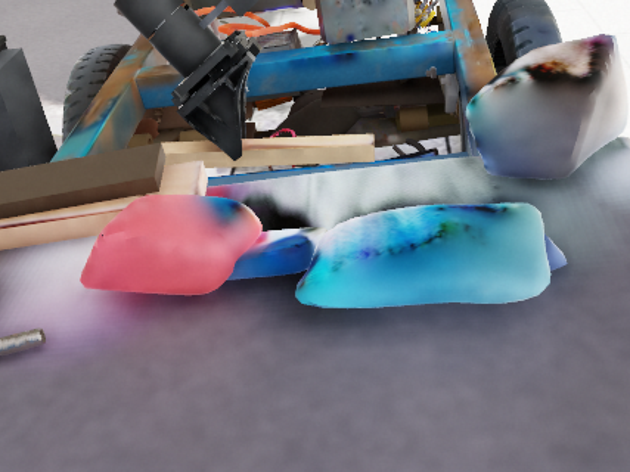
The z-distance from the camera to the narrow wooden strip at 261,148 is 32.7 in.
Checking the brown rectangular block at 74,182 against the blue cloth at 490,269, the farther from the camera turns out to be the brown rectangular block.
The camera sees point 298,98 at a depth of 64.3 in.
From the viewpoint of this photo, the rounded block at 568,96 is 18.3 in away.
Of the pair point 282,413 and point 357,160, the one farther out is point 357,160.
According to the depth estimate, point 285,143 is 32.8 in from the camera.
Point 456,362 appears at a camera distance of 15.4 in.
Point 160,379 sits 16.5 in from the camera.
